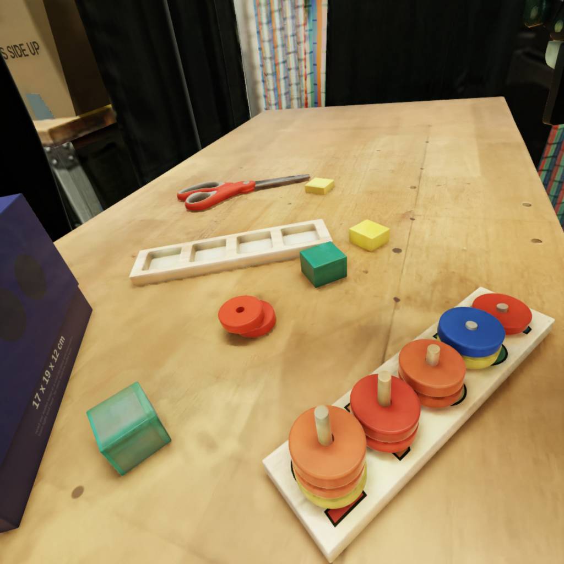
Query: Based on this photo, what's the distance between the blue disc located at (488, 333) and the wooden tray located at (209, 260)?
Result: 10.1 inches
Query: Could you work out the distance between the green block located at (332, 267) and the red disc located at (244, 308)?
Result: 3.6 inches
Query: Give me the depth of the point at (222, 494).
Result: 7.5 inches
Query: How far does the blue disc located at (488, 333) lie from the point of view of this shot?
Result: 8.4 inches
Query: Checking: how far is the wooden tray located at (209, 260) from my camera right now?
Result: 14.2 inches
